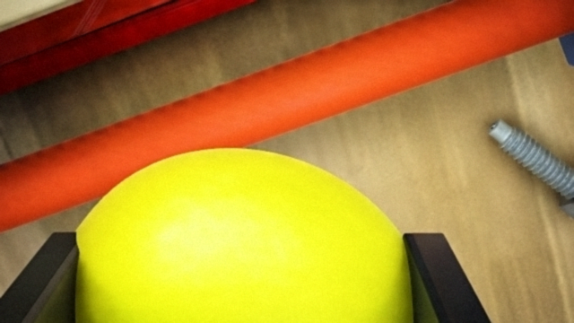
Is the grey screw @ (504, 136) at a distance of less than 40 centimeters from the tips of the gripper fingers?
1: Yes
2: No

1

